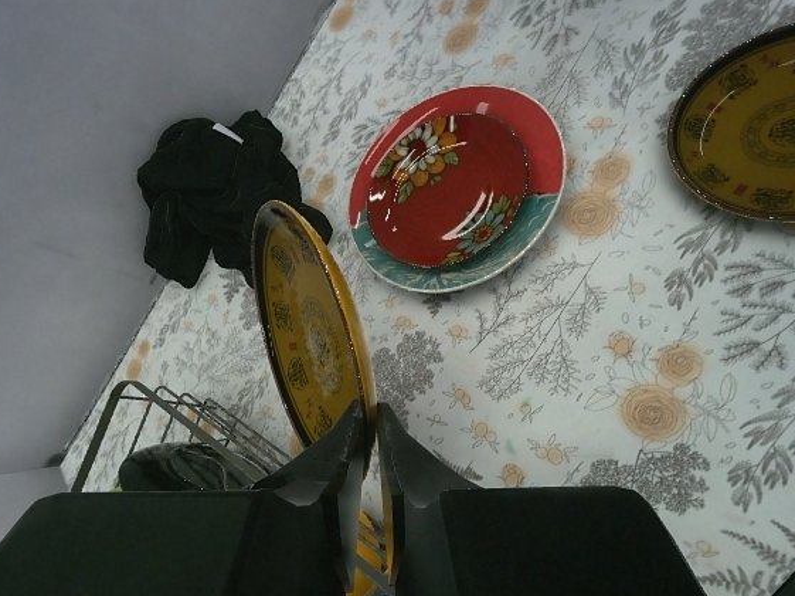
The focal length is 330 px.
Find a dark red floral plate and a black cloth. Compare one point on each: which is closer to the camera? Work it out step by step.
Dark red floral plate: pixel (465, 190), depth ≈ 32.8 cm
Black cloth: pixel (194, 170), depth ≈ 43.5 cm
Comparison: 32.8 < 43.5
Closer: dark red floral plate
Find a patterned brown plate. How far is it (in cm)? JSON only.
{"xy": [319, 366], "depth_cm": 19.7}
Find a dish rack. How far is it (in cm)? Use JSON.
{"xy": [109, 406], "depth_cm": 35.1}
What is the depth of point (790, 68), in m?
0.248
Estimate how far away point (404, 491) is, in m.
0.063
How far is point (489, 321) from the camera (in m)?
0.315
